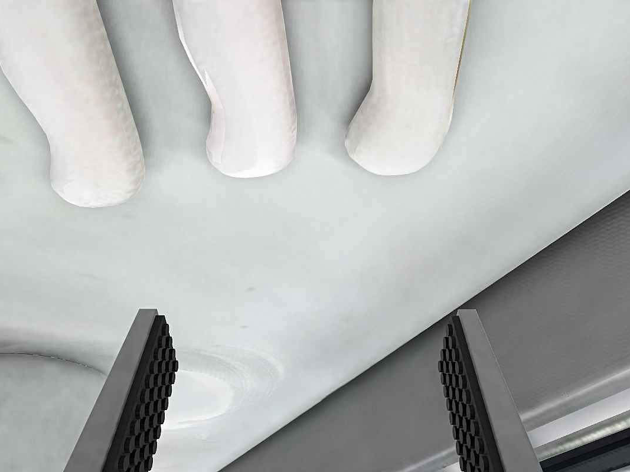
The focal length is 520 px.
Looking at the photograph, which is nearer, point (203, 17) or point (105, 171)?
point (203, 17)

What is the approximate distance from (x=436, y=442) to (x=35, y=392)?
0.246 m

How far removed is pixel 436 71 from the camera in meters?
0.167

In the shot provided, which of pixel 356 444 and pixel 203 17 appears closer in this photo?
pixel 203 17

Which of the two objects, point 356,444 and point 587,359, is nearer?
point 587,359

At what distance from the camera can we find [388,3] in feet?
0.495

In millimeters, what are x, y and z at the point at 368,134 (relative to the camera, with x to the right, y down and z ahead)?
(20, -37, 189)

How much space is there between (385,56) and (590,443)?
1.169ft

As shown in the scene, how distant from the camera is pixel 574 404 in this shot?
0.270 metres

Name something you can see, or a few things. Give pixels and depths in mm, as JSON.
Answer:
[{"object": "knife", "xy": [409, 132], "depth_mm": 185}]

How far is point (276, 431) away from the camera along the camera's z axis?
49.4cm

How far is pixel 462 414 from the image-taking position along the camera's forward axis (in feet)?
0.384

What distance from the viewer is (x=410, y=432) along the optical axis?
0.354 m

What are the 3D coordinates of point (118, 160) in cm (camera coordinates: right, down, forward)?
(-6.8, -2.6, 18.0)

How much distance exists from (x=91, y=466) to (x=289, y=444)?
39.9 cm

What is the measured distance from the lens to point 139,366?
119 mm

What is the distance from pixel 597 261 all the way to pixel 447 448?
147mm

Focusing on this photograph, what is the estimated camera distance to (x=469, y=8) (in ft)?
0.508
